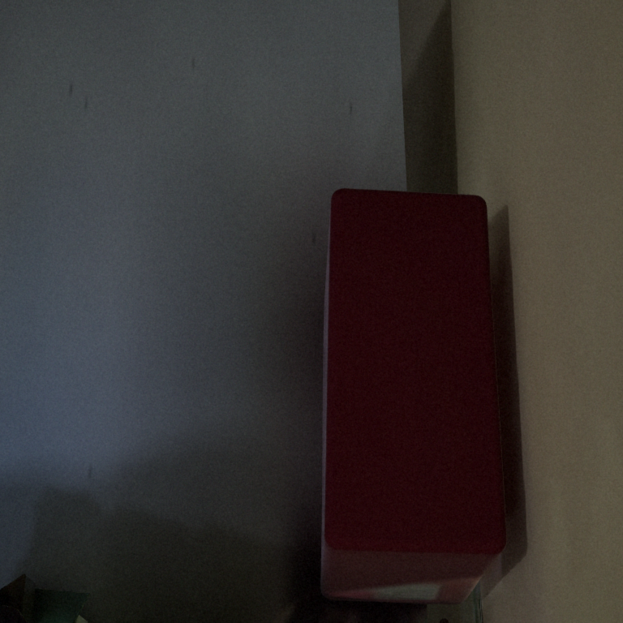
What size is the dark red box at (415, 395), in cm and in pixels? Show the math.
Real size ≈ 25.6 cm
Endpoints: (413, 603), (417, 192)
Size in pixels = √((417 − 413)² + (603 − 192)²) = 411 px
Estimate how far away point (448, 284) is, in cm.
58.9
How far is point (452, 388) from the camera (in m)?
0.562
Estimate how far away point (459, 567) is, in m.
0.561
